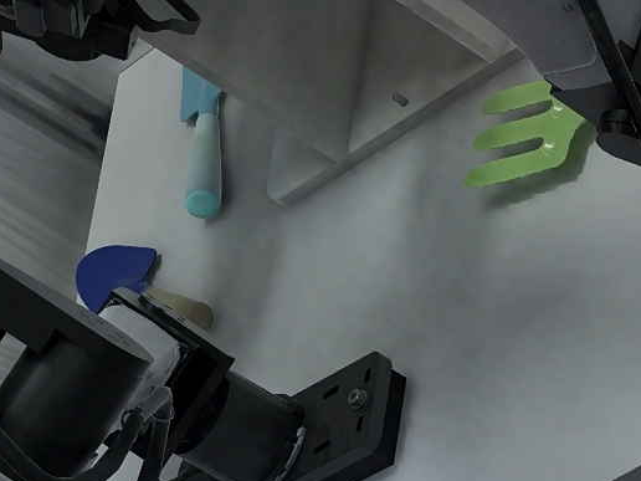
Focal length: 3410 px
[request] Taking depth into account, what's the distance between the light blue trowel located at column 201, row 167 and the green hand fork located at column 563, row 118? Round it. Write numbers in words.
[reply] Forty-one centimetres
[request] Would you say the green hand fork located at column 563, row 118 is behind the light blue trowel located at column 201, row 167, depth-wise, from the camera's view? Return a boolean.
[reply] False
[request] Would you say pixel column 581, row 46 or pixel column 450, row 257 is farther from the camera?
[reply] Pixel column 450, row 257
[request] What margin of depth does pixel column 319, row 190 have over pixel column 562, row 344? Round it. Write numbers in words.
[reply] Thirty-three centimetres
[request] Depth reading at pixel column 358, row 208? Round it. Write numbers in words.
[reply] Two hundred twenty-four centimetres
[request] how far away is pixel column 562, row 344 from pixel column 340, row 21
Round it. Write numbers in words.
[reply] Forty-two centimetres
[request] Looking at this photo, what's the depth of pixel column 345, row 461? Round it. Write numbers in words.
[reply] Two hundred five centimetres
